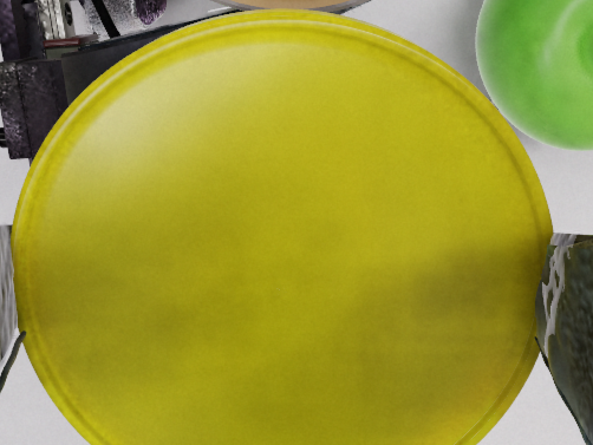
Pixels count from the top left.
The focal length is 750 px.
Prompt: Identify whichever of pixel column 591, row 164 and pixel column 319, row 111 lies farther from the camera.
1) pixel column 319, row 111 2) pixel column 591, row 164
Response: 2) pixel column 591, row 164

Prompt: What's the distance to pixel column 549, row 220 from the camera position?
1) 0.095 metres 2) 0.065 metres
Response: 1) 0.095 metres

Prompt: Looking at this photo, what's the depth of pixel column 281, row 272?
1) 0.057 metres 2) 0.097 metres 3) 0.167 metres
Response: 2) 0.097 metres

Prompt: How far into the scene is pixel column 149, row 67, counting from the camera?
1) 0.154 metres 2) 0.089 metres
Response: 2) 0.089 metres

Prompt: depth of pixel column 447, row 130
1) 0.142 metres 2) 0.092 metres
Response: 2) 0.092 metres

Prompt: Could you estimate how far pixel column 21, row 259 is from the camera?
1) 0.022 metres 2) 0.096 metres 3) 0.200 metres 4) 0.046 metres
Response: 2) 0.096 metres

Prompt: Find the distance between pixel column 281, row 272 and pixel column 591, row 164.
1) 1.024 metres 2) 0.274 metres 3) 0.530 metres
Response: 2) 0.274 metres

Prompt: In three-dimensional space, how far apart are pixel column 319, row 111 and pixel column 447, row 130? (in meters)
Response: 0.016 metres

